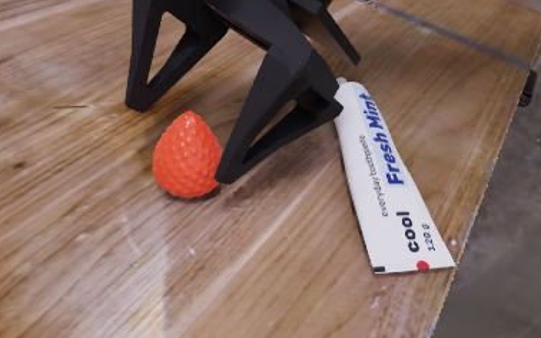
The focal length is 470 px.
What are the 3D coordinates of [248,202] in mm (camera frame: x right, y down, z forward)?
(-13, 21, 297)

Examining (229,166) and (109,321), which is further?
(229,166)

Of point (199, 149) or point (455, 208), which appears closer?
point (199, 149)

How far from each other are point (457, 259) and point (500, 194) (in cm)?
65.7

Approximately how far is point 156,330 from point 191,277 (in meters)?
0.033

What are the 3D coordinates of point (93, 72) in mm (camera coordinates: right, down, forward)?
(-132, -73, 379)

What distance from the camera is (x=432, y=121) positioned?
1.302ft

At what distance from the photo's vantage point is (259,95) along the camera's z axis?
228 mm

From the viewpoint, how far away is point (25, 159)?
0.301m

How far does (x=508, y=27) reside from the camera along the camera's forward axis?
59.4 cm

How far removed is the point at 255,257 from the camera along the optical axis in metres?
0.266

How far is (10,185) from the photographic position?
0.285 metres

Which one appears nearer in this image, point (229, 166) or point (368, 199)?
point (229, 166)

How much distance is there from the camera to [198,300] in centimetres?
24.2

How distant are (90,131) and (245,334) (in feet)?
0.585

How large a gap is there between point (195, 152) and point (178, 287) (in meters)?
0.073

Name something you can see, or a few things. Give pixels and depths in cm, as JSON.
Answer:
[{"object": "orange-red dimpled toy", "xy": [199, 159], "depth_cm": 27.0}]

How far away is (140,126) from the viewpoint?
33.8 centimetres
